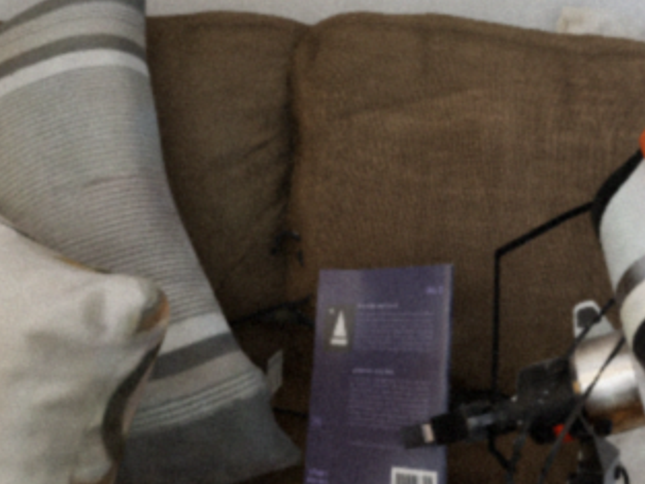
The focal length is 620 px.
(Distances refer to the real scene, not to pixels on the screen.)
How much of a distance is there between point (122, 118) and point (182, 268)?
0.179 m

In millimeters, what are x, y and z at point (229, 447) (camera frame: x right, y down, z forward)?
(-94, 201, 585)

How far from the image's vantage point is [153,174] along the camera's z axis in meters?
0.671

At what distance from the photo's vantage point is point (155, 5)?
0.953 meters

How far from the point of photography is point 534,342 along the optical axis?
697 mm

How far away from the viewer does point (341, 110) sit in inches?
28.59

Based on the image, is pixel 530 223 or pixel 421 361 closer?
pixel 421 361

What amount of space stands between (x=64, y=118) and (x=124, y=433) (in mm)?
356

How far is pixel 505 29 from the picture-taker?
74.3 centimetres

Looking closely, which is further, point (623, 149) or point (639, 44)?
point (639, 44)

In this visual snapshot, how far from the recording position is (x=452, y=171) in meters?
0.685

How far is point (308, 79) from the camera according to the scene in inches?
30.05

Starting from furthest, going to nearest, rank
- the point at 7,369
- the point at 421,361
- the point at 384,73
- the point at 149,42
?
1. the point at 149,42
2. the point at 384,73
3. the point at 421,361
4. the point at 7,369

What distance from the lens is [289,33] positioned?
0.809 m

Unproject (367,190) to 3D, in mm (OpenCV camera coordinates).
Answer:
(52, -60, 714)

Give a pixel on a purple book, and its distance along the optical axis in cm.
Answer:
(384, 344), 60.9 cm

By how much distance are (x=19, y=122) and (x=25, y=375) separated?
35.4 cm

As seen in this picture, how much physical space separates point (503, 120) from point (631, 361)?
12.93 inches
